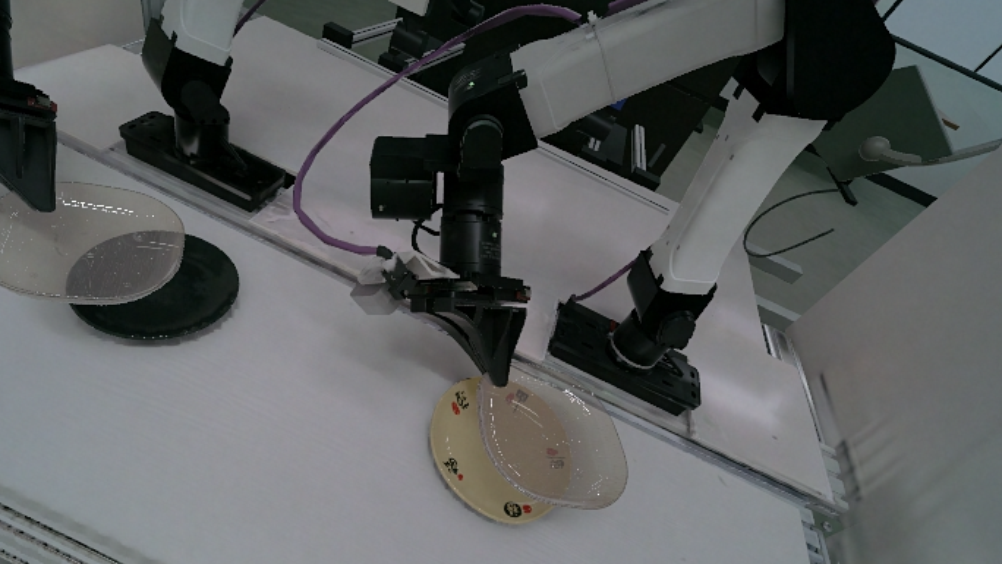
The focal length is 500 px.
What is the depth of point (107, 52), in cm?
78.7
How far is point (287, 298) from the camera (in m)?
0.575
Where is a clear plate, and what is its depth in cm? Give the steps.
Location: (550, 438)
Endpoints: (525, 363), (573, 508)
Apparent span = √((573 − 525)² + (508 − 363)²) = 153 px
Actual span ≈ 14.5 cm
Distance = focal length × actual span / apparent span = 500 × 14.5 / 153 = 47.4 cm
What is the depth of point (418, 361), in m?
0.572
